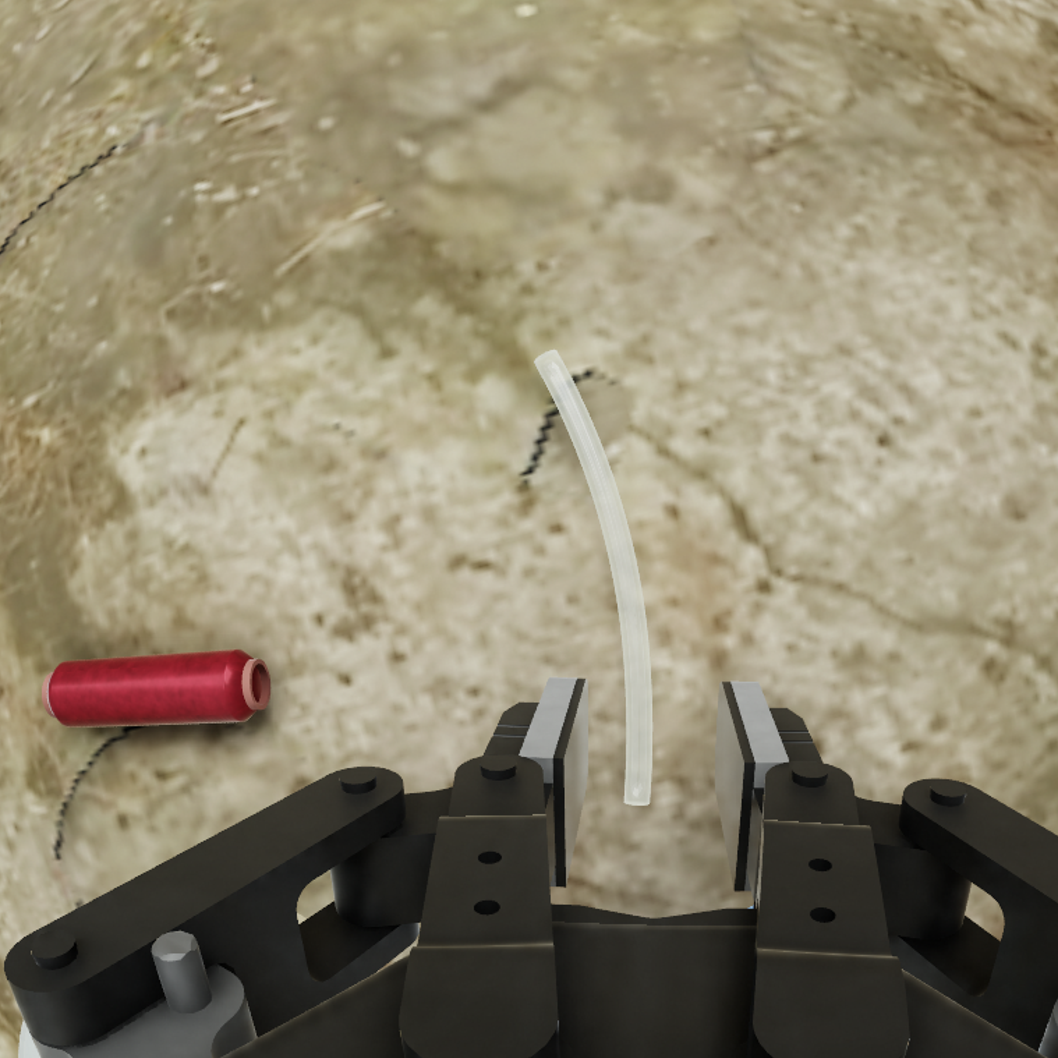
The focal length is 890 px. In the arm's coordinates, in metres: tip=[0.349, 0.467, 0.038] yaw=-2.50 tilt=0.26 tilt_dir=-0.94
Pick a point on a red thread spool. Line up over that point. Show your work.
Red thread spool: pixel (154, 685)
Going straight down, the gripper lands at: (651, 725)
Offset right in the picture: about -0.104 m
Offset up in the picture: about 0.006 m
Picture right, in the arm's axes = (cos(yaw), sin(yaw)) = (cos(-2.50), sin(-2.50)) = (-0.801, -0.598)
Picture up, in the arm's axes = (-sin(yaw), cos(yaw)) = (0.598, -0.801)
Move = offset right * picture right + offset up * picture up = -0.104 * (-0.801, -0.598) + 0.006 * (0.598, -0.801) = (0.087, 0.057) m
New position = tip + move = (0.349, 0.467) + (0.087, 0.057) = (0.436, 0.524) m
Length of the move = sqrt(0.087^2 + 0.057^2) = 0.104 m
Lined up before moving (within 0.02 m)? 0.104 >= 0.02, so no
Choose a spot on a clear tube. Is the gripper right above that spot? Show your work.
Clear tube: pixel (556, 384)
Going straight down, the gripper lands at: (651, 725)
Offset right in the picture: about -0.020 m
Offset up in the picture: about 0.069 m
Picture right, in the arm's axes = (cos(yaw), sin(yaw)) = (cos(-2.50), sin(-2.50)) = (-0.801, -0.598)
Picture up, in the arm's axes = (-sin(yaw), cos(yaw)) = (0.598, -0.801)
Move = offset right * picture right + offset up * picture up = -0.020 * (-0.801, -0.598) + 0.069 * (0.598, -0.801) = (0.057, -0.043) m
New position = tip + move = (0.349, 0.467) + (0.057, -0.043) = (0.406, 0.424) m
Length of the move = sqrt(0.057^2 + (-0.043)^2) = 0.071 m
Lined up (within 0.02 m)? 0.071 >= 0.02, so no
